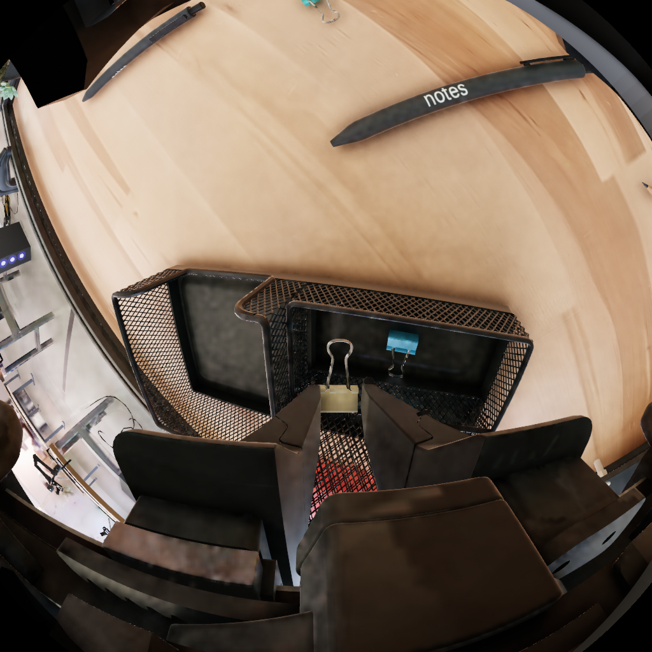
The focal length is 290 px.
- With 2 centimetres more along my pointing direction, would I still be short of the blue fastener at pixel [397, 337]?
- yep
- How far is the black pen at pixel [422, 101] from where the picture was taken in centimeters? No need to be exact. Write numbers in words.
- nine centimetres
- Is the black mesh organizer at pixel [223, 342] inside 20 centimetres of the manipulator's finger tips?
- yep
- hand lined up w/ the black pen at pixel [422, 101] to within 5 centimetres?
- nope
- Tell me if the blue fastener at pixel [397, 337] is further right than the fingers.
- yep
